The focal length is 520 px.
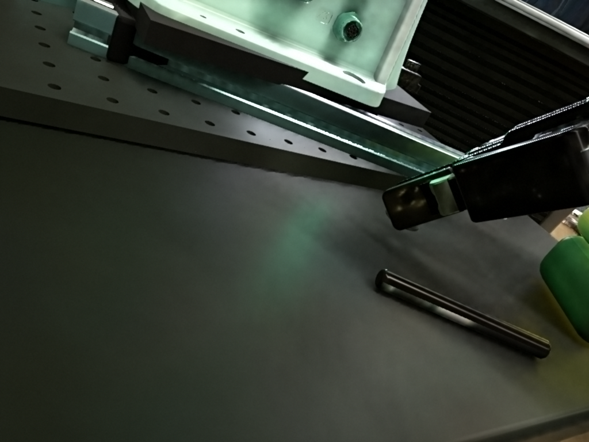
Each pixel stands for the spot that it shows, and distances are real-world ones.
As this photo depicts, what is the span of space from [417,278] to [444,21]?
58.4 cm

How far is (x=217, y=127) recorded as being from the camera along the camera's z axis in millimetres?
274

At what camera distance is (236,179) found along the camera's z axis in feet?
0.88

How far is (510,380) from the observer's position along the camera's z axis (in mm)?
223

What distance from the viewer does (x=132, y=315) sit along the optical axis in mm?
160

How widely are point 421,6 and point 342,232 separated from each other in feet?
0.52

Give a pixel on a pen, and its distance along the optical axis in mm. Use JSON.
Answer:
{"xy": [540, 349], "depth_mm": 241}

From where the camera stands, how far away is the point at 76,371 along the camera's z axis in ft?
0.45

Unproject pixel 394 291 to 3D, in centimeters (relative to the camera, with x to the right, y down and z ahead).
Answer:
(4.5, 3.1, 23.2)

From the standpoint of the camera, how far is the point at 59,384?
0.428 ft

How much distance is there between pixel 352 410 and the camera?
167 millimetres

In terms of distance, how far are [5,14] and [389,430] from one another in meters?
0.28

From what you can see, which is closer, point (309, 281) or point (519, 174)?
point (519, 174)

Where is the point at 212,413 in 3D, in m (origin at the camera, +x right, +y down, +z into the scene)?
(-0.023, 0.053, 0.143)

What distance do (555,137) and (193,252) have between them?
0.448 ft

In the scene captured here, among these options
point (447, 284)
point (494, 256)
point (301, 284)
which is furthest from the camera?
point (494, 256)

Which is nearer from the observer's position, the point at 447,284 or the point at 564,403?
the point at 564,403

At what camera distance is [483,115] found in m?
0.81
